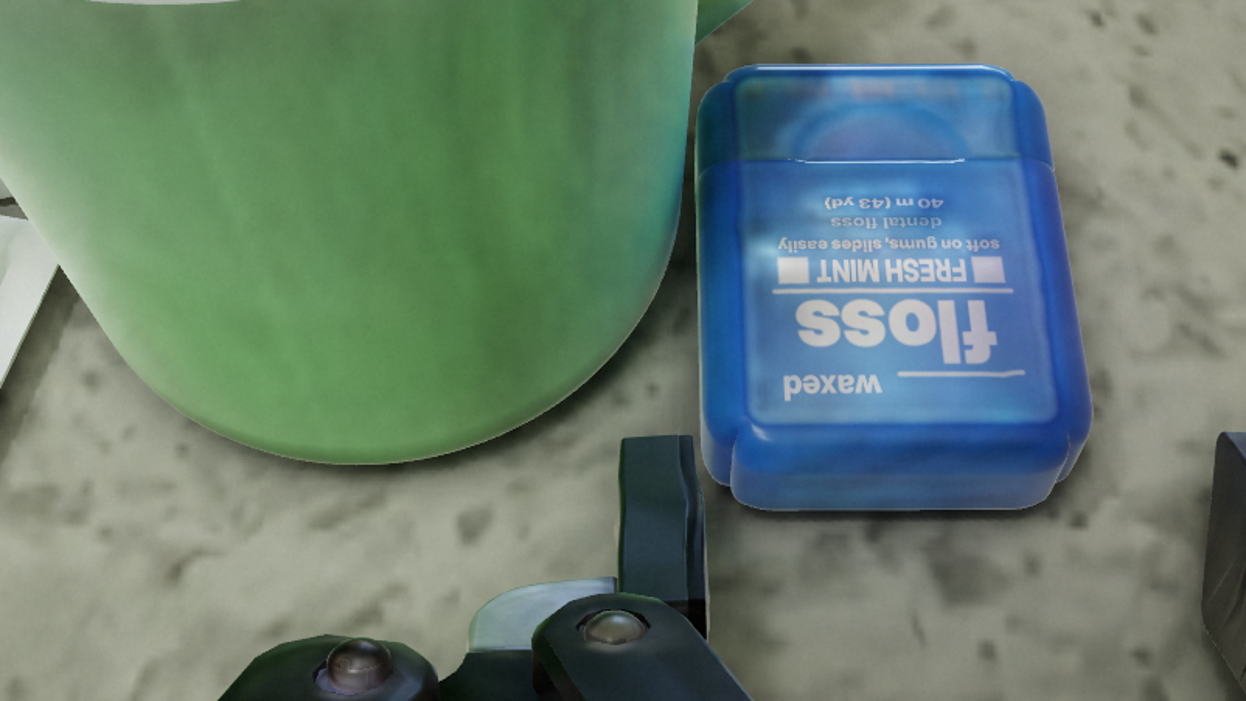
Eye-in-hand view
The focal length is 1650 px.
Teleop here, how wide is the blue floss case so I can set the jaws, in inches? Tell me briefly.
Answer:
The true width of the blue floss case is 1.6 in.
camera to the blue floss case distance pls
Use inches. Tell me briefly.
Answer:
From the viewpoint of this photo, the blue floss case is 6.9 in away.
